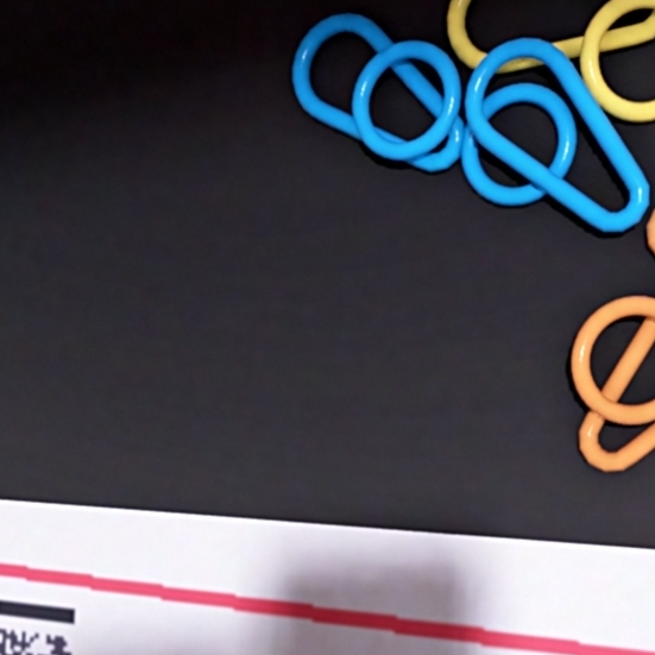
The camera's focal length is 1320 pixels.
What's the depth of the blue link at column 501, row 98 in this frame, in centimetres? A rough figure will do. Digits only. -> 27
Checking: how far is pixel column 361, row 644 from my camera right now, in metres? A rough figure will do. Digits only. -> 0.27
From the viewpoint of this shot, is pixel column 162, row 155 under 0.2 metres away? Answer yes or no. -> No.
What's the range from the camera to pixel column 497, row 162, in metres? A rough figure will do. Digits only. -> 0.27
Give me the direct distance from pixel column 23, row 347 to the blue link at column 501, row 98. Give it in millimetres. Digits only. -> 133
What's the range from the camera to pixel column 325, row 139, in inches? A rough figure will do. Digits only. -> 12
